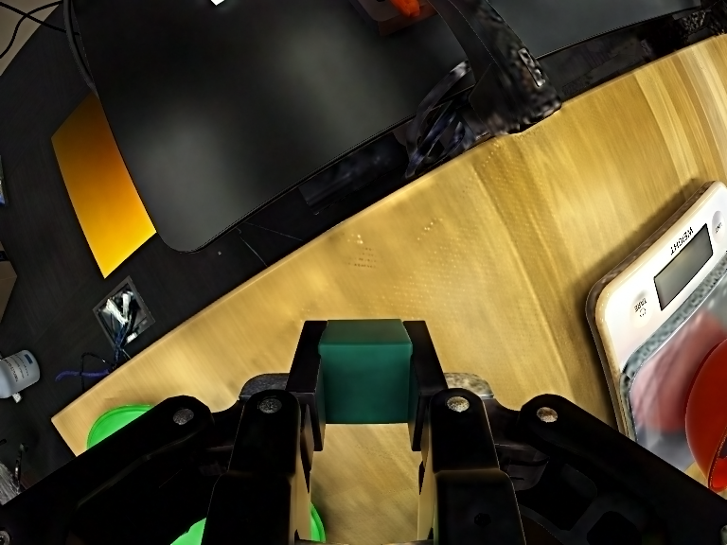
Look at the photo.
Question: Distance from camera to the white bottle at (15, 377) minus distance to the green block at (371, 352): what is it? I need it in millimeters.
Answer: I'd say 704 mm.

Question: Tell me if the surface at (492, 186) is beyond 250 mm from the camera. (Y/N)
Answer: N

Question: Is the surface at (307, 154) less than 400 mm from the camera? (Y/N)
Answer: Y

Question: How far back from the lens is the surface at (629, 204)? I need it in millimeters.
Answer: 150 mm.

